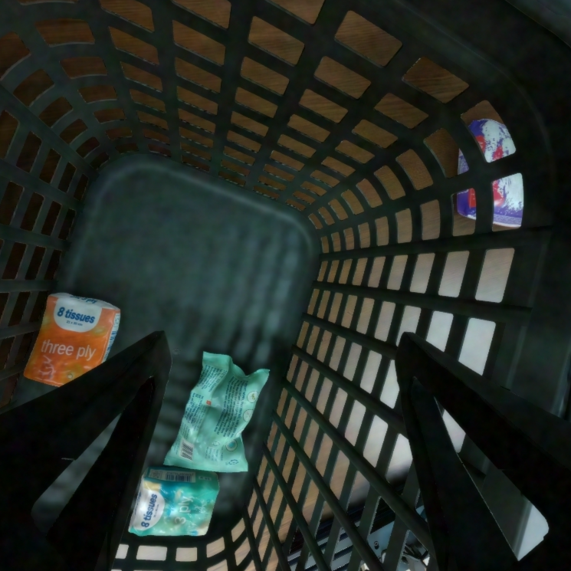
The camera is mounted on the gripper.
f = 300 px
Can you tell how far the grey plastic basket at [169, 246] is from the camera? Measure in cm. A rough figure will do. 30
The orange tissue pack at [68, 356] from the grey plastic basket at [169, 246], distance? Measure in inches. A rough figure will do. 5
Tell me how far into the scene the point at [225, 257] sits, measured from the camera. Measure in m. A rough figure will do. 0.32
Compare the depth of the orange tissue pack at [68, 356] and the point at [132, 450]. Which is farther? orange tissue pack at [68, 356]
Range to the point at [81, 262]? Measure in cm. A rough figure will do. 28
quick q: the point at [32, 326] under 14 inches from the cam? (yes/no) yes
